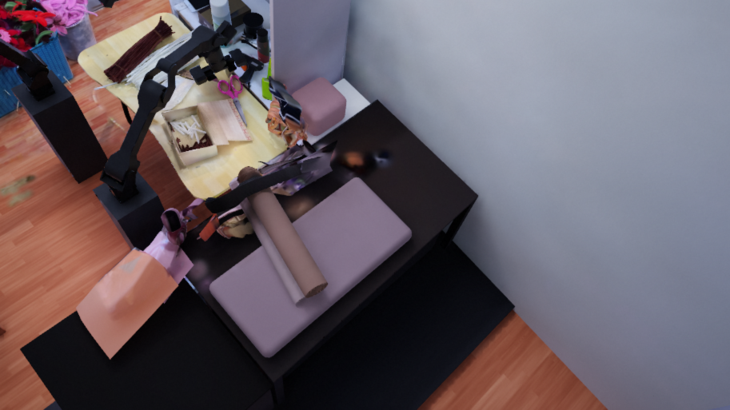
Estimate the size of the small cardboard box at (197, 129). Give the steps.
Actual size: about 23.9 cm
Opposite edges: (172, 140), (239, 113)
Size in pixels = sqrt((239 - 172)^2 + (140 - 113)^2) = 72 px
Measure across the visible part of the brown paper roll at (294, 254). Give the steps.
Actual size: about 35.3 cm
Opposite edges: (257, 191), (318, 293)
Size in pixels = sqrt((318 - 257)^2 + (293 - 191)^2) = 119 px
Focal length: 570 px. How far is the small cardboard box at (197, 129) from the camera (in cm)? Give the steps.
Distance from the camera = focal length * actual size / size in pixels = 570 * 23.9 / 72 = 189.2 cm
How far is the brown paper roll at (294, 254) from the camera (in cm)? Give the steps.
Distance from the camera = focal length * actual size / size in pixels = 570 * 35.3 / 119 = 169.1 cm
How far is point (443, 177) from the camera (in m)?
2.045
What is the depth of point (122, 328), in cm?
162.8
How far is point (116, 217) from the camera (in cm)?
178.6
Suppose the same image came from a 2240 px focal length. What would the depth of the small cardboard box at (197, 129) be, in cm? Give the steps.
Distance from the camera = focal length * actual size / size in pixels = 2240 * 23.9 / 72 = 743.6 cm
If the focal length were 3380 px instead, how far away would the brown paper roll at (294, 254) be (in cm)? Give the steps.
Distance from the camera = focal length * actual size / size in pixels = 3380 * 35.3 / 119 = 1002.6 cm
